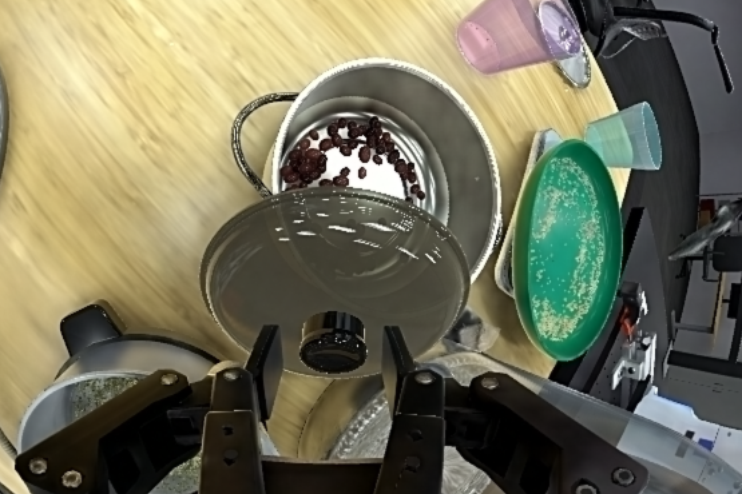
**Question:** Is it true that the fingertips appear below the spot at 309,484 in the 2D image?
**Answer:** no

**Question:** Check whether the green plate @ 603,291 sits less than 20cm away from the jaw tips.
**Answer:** no

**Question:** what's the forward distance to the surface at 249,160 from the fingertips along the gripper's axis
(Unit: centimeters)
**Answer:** 5.1cm

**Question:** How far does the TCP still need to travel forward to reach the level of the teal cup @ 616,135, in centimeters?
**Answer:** 16.0cm

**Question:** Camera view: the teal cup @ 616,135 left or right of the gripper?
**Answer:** right

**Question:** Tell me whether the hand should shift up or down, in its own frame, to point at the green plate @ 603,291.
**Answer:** down

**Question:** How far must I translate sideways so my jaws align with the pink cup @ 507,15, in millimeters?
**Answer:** right 114mm

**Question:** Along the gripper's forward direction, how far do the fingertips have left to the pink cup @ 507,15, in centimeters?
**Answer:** 7.1cm

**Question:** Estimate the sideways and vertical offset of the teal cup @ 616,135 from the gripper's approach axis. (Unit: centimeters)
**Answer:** right 29.9cm / up 12.4cm

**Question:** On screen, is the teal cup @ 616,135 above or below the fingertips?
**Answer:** above

